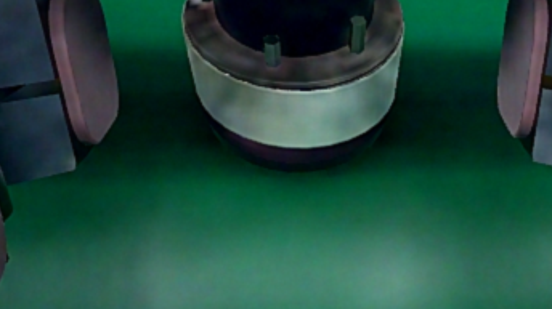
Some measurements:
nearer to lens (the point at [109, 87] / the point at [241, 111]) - the point at [109, 87]
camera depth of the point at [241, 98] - 170 millimeters
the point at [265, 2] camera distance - 154 millimeters
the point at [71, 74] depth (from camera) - 118 millimeters
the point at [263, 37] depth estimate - 163 millimeters
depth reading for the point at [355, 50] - 166 millimeters
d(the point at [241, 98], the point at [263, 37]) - 18 millimeters
